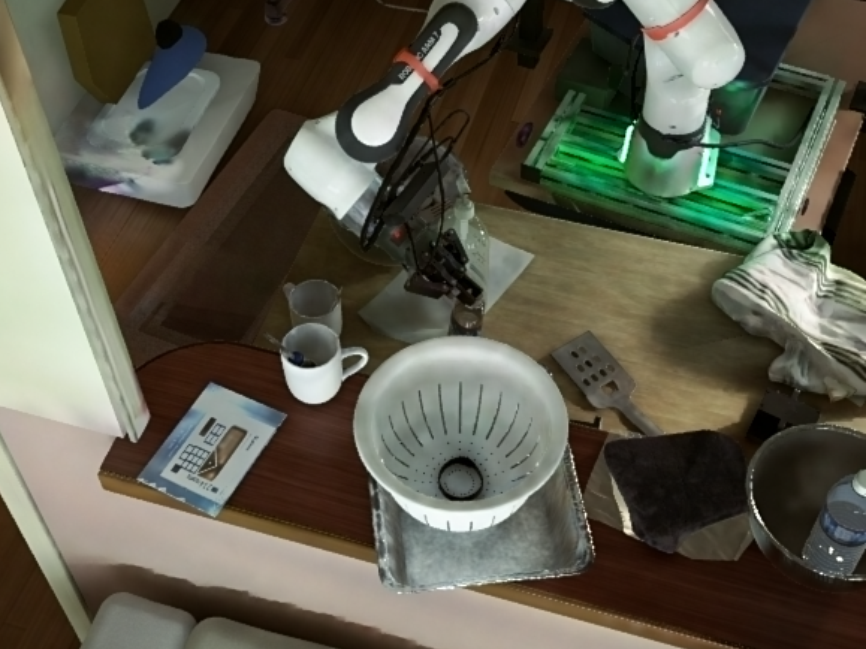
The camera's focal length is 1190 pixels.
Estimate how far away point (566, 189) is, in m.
2.29
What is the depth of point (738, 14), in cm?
237.3
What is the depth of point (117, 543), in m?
1.97
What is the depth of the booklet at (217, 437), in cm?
174.6
